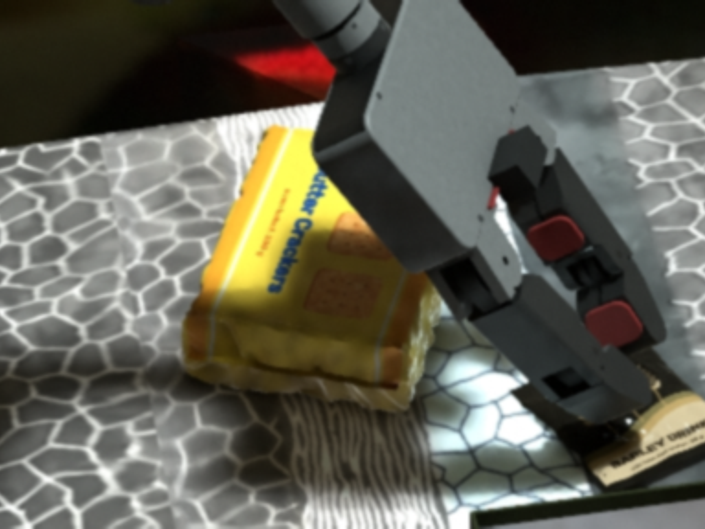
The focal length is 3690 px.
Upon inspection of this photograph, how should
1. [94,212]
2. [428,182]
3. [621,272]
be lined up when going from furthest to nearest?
[94,212] > [621,272] > [428,182]

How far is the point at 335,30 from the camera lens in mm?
2254

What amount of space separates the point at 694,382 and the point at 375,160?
0.348 metres

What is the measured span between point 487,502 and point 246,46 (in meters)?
0.943

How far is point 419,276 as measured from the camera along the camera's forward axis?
2429 mm

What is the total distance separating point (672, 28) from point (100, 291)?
3.118ft

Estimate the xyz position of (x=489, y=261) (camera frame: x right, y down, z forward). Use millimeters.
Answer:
(83, -2, 2245)

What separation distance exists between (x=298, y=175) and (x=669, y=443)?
327 mm

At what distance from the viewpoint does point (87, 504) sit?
7.739 ft

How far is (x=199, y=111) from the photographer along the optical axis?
128.54 inches

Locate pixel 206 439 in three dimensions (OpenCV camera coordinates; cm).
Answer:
(-9.5, 11.4, 240.2)

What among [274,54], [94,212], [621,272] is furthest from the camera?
[274,54]

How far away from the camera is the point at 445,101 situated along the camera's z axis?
226.7cm

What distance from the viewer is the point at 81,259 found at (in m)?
2.541

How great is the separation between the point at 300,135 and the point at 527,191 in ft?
1.013

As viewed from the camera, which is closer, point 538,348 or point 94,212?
point 538,348

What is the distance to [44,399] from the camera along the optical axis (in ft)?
7.987

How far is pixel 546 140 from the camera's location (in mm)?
2358

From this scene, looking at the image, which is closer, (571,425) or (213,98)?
(571,425)

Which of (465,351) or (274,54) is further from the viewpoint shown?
(274,54)

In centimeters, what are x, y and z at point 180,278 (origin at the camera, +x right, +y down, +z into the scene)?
(-11.7, 0.9, 252.4)

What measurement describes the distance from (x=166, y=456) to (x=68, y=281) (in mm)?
189

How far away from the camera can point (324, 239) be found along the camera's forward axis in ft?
8.068
